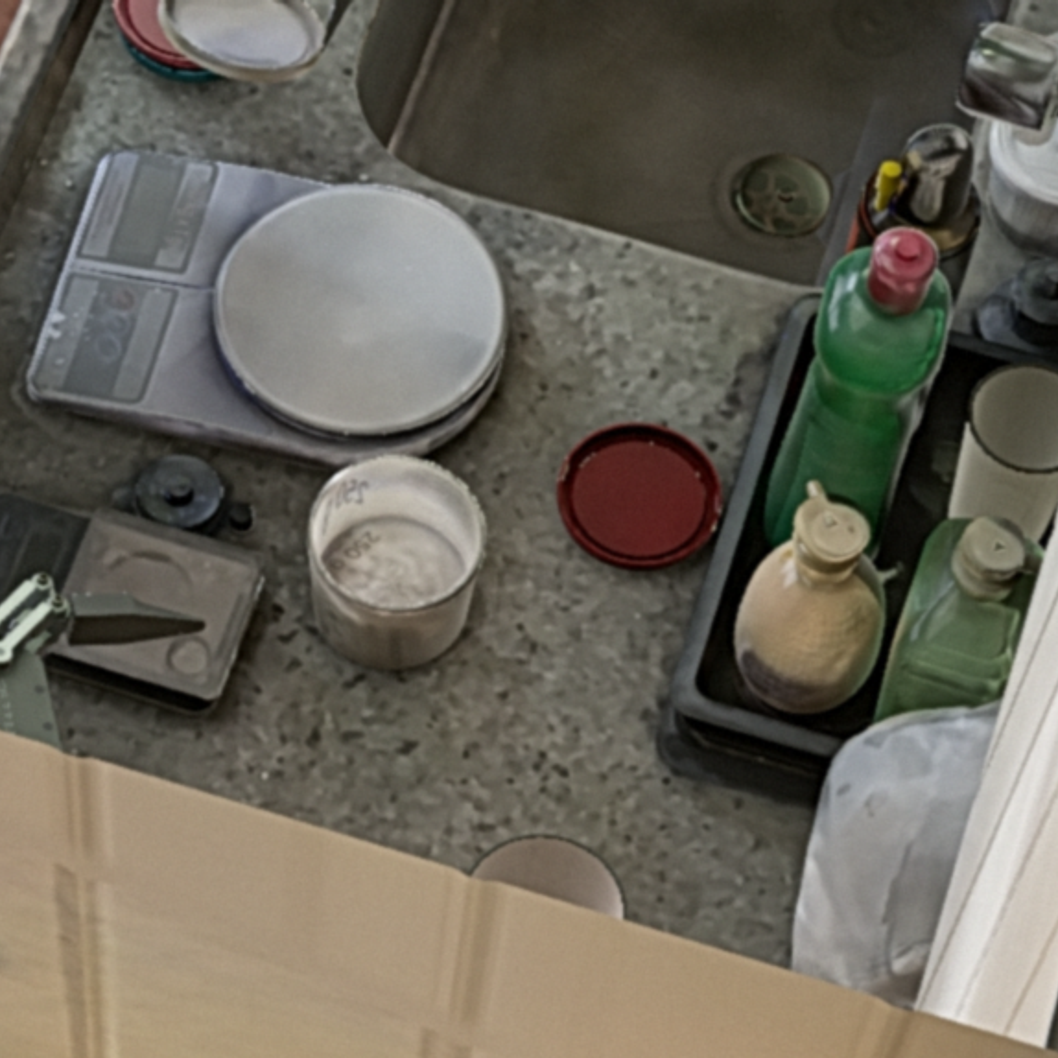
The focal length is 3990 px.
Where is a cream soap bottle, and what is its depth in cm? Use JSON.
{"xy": [784, 625], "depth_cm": 185.3}
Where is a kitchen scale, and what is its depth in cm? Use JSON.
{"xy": [402, 332], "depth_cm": 197.9}
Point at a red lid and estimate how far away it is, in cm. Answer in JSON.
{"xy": [629, 522], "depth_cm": 196.9}
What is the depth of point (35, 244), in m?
2.04
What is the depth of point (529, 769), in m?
1.91
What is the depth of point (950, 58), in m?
2.36
